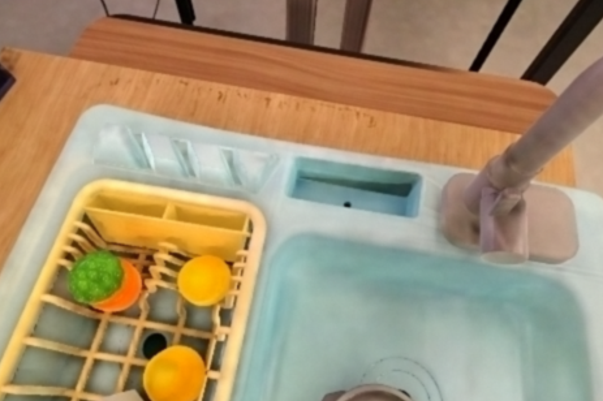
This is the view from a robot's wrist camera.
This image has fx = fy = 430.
The longest measurement of the toy vegetable at (106,275) is around 0.048 m.
The yellow toy food at (206,274) and the toy vegetable at (106,275) are 0.059 m apart.
The z-distance from the camera to the toy vegetable at (106,275) is 0.260 m.
